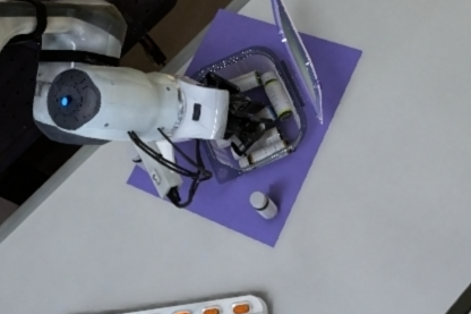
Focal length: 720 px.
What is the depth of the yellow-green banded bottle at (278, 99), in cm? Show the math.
Actual size ≈ 8.1 cm
Edges: (265, 72), (287, 118)
Size in pixels = sqrt((287 - 265)^2 + (118 - 72)^2) = 51 px
Depth = focal length * actual size / size in pixels = 720 * 8.1 / 51 = 114.4 cm
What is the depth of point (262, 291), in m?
1.016
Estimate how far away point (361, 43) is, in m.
1.157
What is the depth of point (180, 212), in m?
1.085
